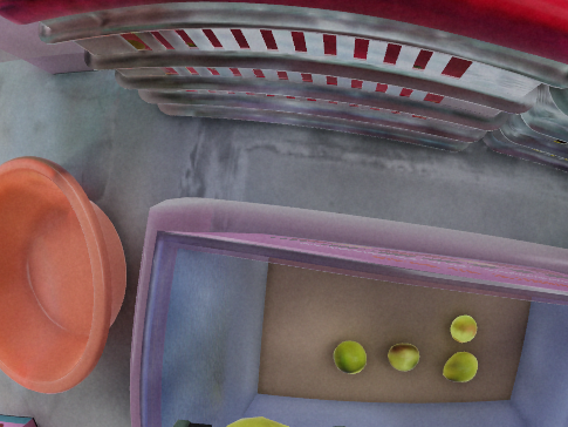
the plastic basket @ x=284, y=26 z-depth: 7.2 in
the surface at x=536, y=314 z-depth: 13.2 in
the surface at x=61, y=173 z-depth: 13.0 in
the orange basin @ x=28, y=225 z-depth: 17.6 in
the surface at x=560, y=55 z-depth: 5.0 in
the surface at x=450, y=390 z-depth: 14.4 in
